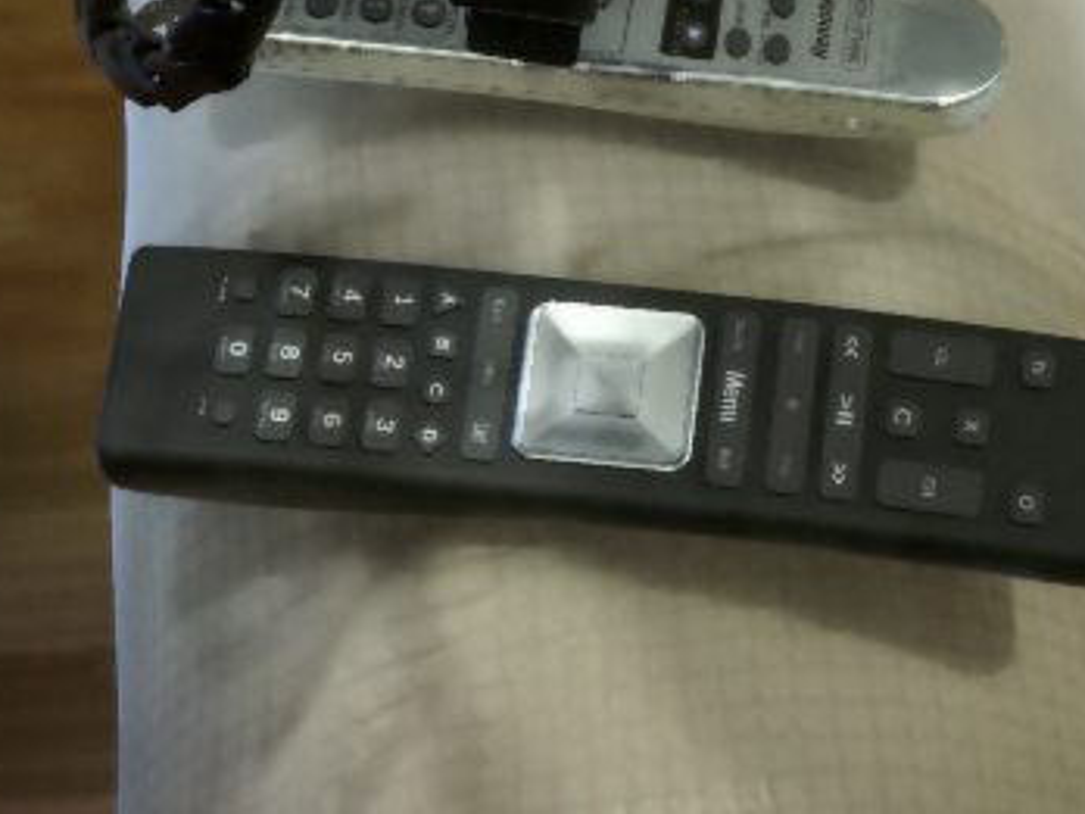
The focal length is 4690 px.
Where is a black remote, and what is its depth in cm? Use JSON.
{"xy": [905, 400], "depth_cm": 85.3}
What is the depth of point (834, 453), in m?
0.849
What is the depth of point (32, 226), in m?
1.712
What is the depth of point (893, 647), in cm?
86.2
